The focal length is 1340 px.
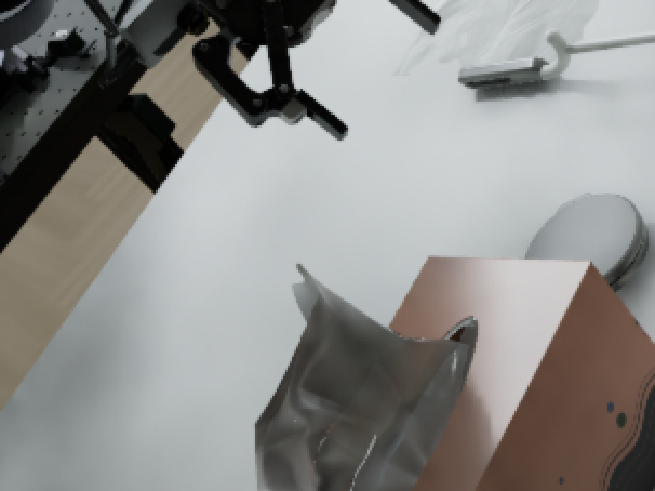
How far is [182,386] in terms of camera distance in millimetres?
1050

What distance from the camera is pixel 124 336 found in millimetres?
1157

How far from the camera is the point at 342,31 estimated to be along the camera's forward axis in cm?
128.4

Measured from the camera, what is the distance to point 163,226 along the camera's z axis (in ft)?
4.089

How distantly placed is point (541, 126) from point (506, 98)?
0.204 ft

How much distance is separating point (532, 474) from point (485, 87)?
0.491 meters

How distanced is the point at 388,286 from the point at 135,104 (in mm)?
534

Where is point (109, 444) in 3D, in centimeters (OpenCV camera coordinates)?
(-17.0, 15.6, 106.0)

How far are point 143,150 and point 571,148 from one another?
0.658m

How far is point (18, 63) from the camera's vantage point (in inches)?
56.19

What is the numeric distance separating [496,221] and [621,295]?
14.9 cm

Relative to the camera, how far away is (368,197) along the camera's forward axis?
1062mm

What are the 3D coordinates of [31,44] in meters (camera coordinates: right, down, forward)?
(-0.327, -0.222, 1.517)

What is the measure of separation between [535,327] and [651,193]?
0.789 ft

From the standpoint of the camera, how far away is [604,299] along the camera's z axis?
26.30 inches

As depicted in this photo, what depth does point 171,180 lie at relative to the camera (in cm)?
129.7

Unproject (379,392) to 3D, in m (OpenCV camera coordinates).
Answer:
(0.025, 0.071, 0.642)

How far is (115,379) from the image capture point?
1.118 metres

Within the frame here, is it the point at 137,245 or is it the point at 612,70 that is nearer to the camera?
the point at 612,70
